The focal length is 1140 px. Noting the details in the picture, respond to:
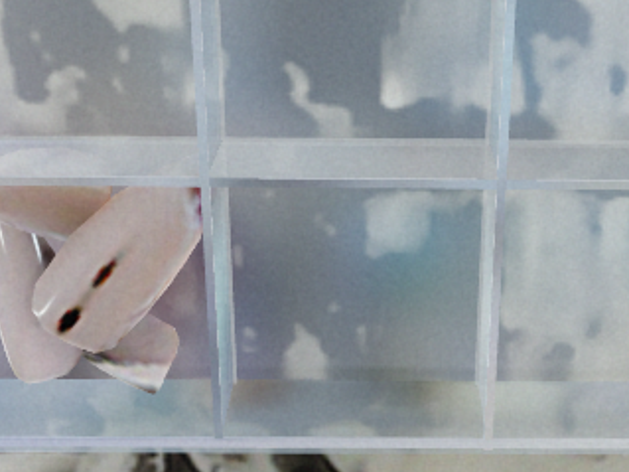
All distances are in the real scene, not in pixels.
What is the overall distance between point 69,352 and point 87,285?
1.2 centimetres

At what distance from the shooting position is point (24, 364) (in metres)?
0.149

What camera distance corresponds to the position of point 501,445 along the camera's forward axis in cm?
13.7

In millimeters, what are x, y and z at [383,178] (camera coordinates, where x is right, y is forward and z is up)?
(8, 126, 6)

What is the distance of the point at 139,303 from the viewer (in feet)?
0.472

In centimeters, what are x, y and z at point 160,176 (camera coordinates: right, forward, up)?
(-1.7, 12.7, 0.6)

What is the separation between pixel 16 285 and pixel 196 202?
0.083ft

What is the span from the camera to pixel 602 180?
0.125 metres

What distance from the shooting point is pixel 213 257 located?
13.1cm

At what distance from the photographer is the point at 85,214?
14.0cm

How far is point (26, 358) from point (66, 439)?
14mm

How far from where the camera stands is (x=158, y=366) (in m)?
0.147

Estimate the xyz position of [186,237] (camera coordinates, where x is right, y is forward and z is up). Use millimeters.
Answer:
(-16, 142, 0)

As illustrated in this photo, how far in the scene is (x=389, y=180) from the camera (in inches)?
4.95

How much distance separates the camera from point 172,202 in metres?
0.139
